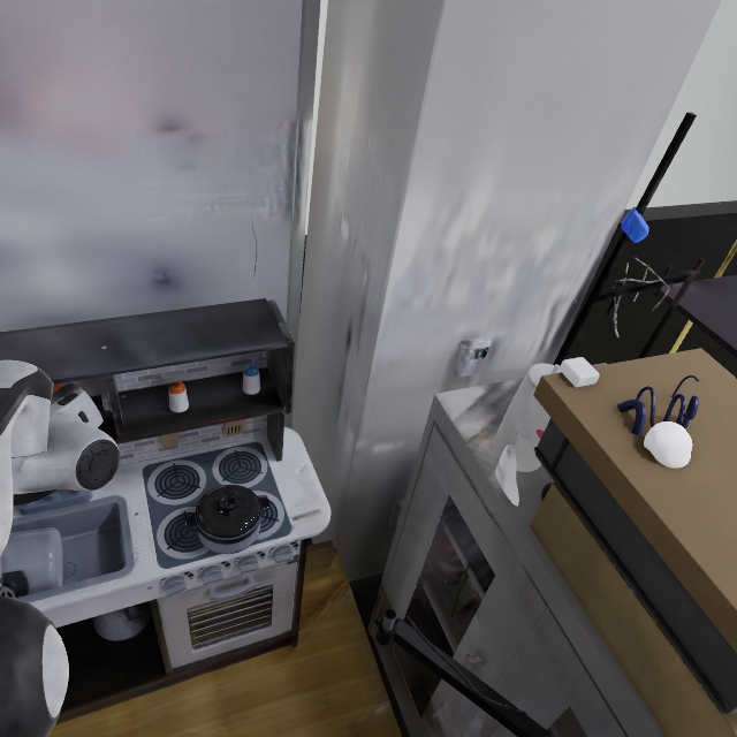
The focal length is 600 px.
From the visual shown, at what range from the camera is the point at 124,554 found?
3.638ft

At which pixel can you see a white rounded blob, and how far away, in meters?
(662, 446), 0.784 meters

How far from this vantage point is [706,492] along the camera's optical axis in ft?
2.513

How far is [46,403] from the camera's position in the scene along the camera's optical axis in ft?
2.541

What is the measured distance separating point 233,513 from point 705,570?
77.6cm

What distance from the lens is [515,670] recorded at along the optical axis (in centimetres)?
110.5

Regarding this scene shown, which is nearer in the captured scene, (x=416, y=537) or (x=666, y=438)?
(x=666, y=438)

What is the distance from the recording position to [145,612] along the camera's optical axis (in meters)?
1.425

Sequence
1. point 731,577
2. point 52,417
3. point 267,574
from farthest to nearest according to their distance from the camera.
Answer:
point 267,574
point 52,417
point 731,577

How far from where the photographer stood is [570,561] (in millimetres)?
932

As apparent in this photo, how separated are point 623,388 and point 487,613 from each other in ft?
1.789

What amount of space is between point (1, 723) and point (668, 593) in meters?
0.720

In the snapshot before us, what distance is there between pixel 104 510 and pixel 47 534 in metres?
0.132

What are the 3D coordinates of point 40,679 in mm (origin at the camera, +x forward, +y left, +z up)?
(430, 236, -225)

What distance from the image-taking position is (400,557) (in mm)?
1573

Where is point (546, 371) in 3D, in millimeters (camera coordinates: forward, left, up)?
(1038, -310, -5)

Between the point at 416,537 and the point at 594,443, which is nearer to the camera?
the point at 594,443

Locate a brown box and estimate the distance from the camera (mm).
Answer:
(561, 525), 940 mm

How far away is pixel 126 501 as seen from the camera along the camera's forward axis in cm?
119.4
